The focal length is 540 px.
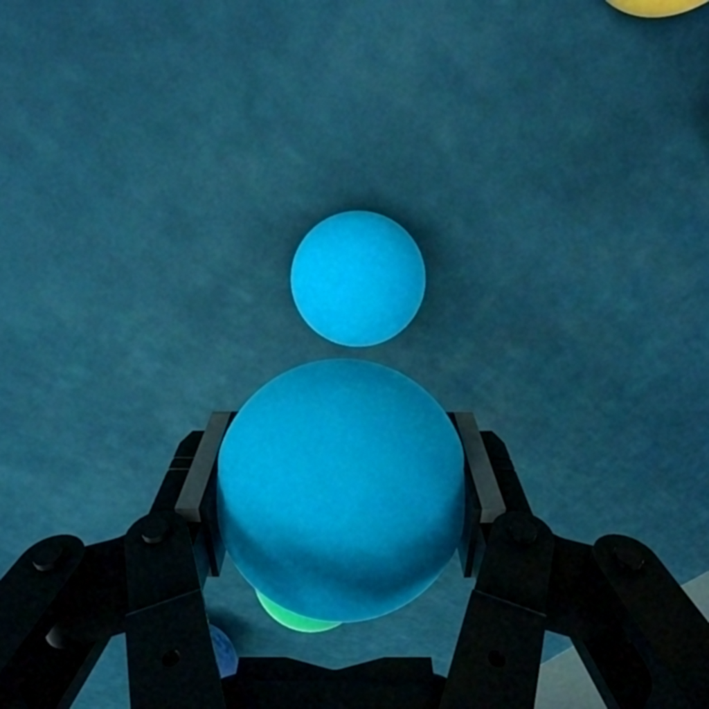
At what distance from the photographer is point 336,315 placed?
0.185 meters

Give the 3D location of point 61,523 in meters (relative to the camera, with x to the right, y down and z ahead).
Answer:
(-0.168, 0.097, 0.308)

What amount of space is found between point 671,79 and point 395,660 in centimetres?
20.9

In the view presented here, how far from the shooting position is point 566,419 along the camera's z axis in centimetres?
27.0

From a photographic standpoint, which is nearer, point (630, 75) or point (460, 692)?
point (460, 692)

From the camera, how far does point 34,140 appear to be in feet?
0.659

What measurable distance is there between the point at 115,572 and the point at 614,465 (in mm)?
260

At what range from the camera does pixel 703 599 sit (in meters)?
1.514

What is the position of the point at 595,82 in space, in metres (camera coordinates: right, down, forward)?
(0.086, -0.097, 0.191)

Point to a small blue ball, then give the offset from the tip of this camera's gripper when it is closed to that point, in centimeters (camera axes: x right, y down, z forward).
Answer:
(354, 267), offset (0.3, -5.3, 3.1)

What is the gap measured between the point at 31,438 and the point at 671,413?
1.065 feet

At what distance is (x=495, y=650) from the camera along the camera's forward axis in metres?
0.080

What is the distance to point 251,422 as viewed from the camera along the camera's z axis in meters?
0.118

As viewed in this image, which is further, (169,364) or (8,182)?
(169,364)

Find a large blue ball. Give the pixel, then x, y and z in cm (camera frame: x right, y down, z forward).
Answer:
(387, 483), at (0.7, 2.6, 10.7)

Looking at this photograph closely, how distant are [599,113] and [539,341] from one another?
9.6 centimetres

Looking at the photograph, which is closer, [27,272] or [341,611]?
[341,611]

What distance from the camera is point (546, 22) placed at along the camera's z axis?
0.182 m

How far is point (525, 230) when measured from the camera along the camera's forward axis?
219 millimetres
